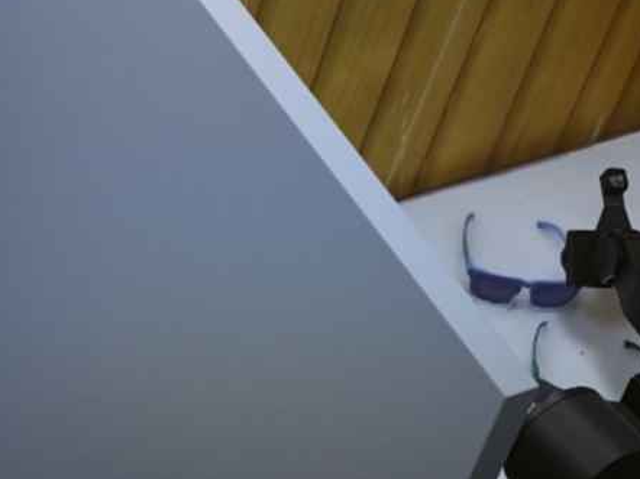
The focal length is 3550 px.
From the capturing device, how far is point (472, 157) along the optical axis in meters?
4.357

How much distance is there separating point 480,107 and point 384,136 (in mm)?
144

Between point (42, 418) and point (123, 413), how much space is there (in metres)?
0.158

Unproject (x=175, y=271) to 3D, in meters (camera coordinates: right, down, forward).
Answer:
(-0.125, 0.028, 3.085)

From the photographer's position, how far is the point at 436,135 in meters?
4.271

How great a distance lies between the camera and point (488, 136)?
4.344m

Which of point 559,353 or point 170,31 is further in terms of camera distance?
point 559,353

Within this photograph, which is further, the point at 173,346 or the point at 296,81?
the point at 173,346

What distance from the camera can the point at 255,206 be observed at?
9.682 ft

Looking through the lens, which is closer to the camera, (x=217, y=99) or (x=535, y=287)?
(x=217, y=99)

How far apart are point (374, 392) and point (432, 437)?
0.254 ft

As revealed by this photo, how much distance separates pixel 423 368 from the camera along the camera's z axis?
2.804 metres

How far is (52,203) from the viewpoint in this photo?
323.7 centimetres

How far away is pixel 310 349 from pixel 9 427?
571 millimetres

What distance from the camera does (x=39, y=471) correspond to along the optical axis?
133.38 inches

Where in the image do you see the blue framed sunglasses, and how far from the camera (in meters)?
(545, 293), 4.231 meters

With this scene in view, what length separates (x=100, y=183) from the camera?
315.6 centimetres

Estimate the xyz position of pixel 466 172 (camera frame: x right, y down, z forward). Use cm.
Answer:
(18.1, -8.2, 437.6)
